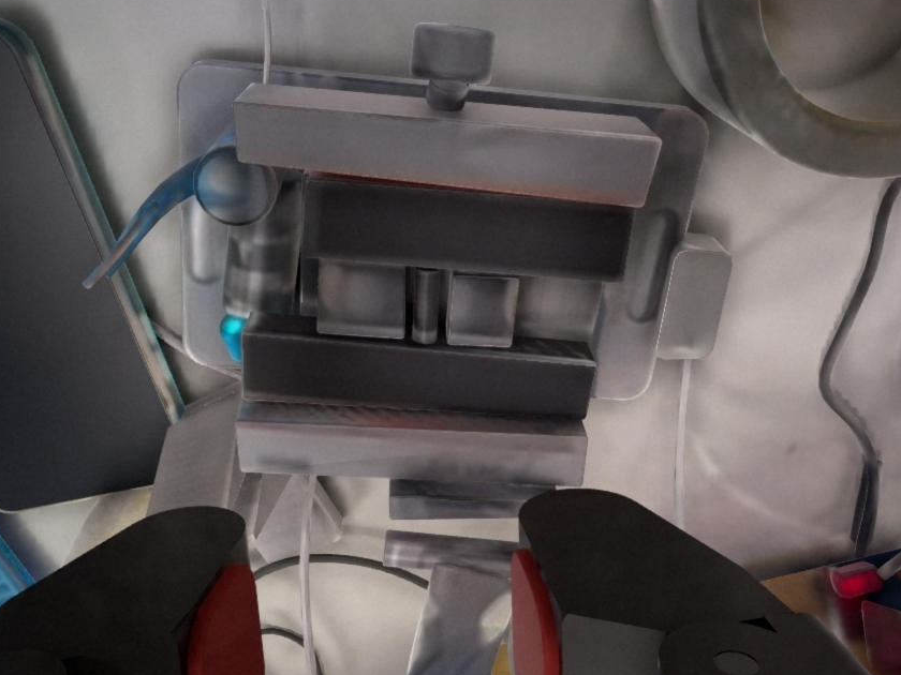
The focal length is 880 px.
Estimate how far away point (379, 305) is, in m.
0.243
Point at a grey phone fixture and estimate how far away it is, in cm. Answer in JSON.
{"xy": [434, 270], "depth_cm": 23.9}
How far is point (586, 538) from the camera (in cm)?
16.4
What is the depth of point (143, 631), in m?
0.141
